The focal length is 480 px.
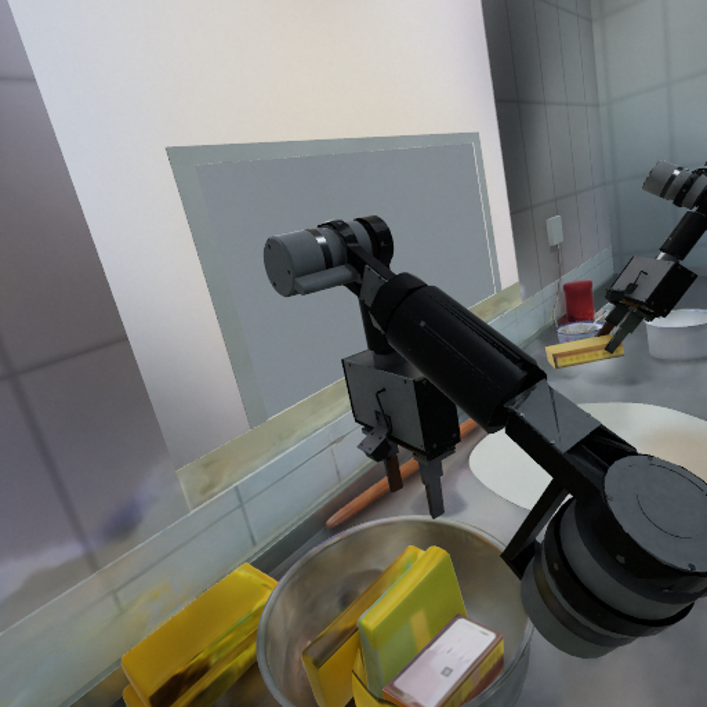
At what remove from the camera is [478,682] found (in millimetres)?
480

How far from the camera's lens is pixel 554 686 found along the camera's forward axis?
0.492 metres

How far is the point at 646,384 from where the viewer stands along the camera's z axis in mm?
1093

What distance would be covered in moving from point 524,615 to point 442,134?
3.257 feet

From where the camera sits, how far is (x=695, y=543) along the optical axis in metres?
0.264

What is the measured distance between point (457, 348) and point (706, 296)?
5.578ft

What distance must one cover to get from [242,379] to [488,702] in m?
0.503

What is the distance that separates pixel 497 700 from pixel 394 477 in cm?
24.4

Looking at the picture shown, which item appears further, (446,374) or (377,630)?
(377,630)

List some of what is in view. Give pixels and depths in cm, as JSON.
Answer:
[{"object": "long brown wooden rolling pin", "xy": [339, 517], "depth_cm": 83.2}, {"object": "red plastic jar", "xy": [584, 305], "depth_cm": 158.3}, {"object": "yellow pack", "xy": [218, 619], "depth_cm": 59.2}]

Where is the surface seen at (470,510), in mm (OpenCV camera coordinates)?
(194, 260, 800)

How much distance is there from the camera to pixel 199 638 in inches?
22.36

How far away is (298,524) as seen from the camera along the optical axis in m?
0.804

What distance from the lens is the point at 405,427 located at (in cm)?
49.8

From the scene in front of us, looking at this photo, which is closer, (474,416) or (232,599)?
(474,416)

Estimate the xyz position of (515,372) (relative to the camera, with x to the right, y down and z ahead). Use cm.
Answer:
(10.9, 1.2, 32.3)

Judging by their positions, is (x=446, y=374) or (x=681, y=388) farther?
(x=681, y=388)

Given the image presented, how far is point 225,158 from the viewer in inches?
27.88
